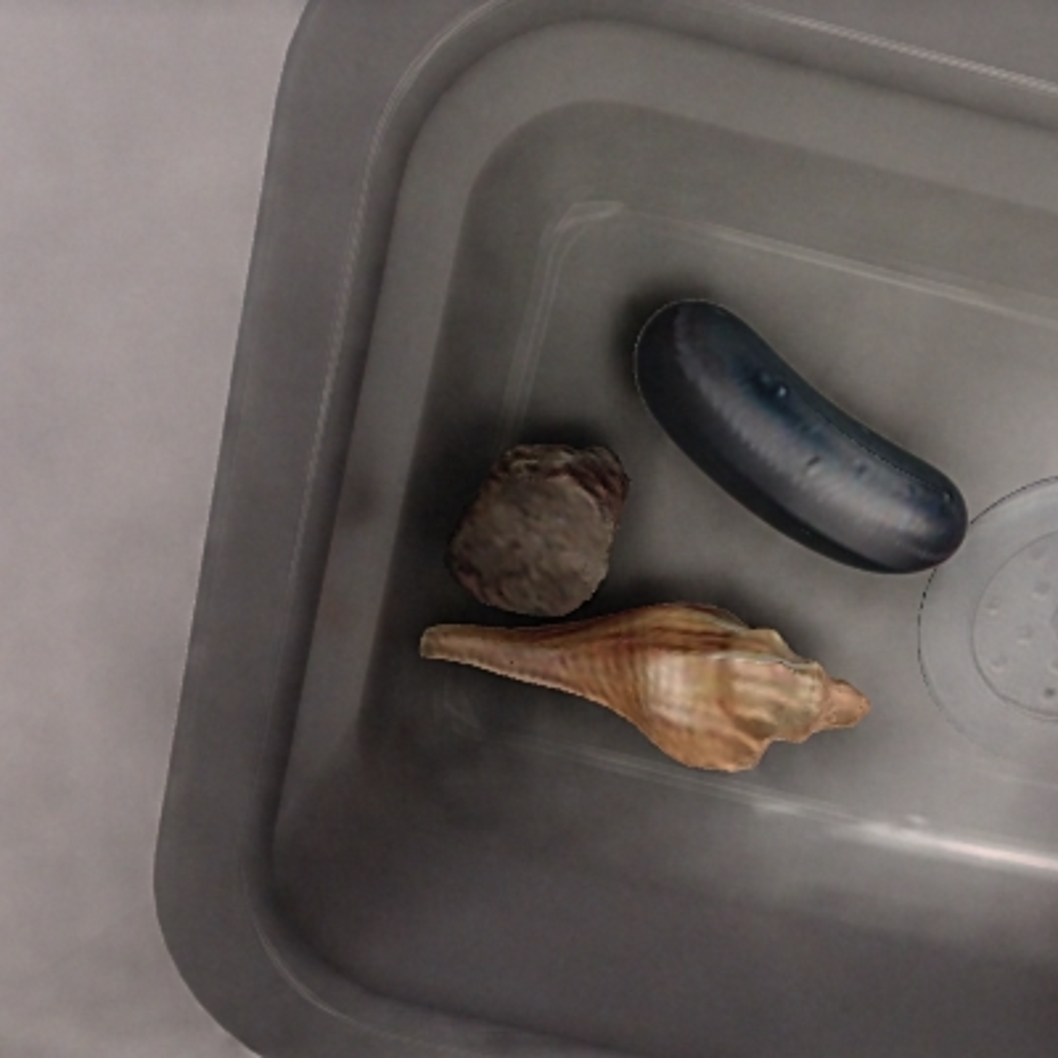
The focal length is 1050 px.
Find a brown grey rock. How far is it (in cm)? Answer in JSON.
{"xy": [532, 546], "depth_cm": 18.5}
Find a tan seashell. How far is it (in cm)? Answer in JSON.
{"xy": [728, 678], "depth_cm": 18.6}
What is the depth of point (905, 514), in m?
0.181
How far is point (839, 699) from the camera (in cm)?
19.0
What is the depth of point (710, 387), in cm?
17.6
